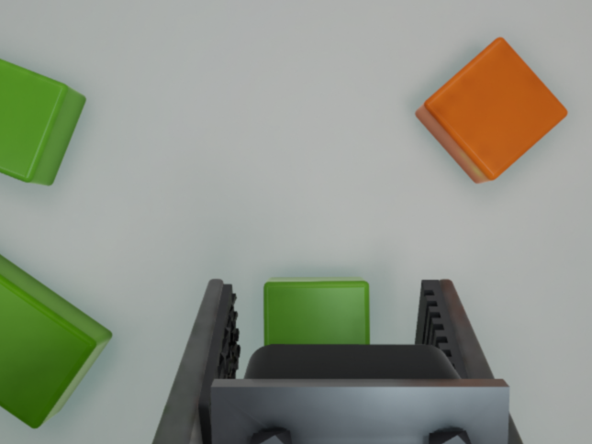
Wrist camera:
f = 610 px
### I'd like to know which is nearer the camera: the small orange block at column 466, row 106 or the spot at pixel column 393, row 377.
The spot at pixel column 393, row 377.

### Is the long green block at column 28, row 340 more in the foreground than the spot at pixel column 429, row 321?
No.

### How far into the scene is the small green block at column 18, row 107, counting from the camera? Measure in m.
Approx. 0.167 metres.

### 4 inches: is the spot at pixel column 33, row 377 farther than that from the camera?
Yes.

